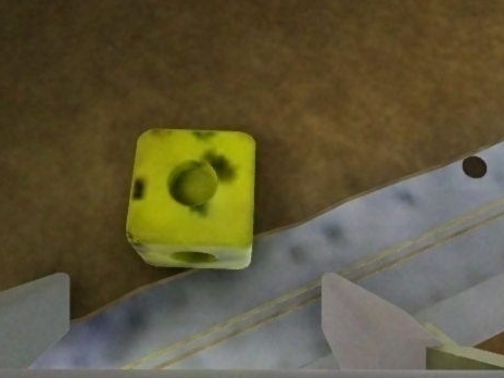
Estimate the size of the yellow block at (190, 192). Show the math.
True size ≈ 4.5 cm
Edges: (188, 267), (193, 130)
Size in pixels = √((193 − 188)² + (267 − 130)²) = 137 px
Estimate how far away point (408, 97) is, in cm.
19.5
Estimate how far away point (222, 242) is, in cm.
13.6
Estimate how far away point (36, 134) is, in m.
0.187
